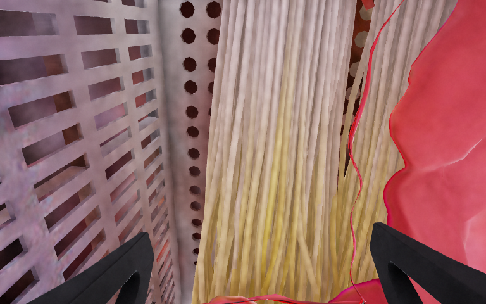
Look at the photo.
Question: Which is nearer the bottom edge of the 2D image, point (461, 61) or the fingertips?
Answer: the fingertips

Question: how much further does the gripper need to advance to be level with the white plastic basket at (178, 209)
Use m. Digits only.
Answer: 0.151

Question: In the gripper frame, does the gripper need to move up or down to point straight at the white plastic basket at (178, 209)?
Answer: down

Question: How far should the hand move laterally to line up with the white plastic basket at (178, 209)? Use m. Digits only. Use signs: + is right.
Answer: -0.075

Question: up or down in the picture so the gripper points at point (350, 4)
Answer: up

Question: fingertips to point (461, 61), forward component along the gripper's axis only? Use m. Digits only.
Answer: 0.037

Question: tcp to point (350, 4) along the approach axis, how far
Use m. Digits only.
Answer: 0.086

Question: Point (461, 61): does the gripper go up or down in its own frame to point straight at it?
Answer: up

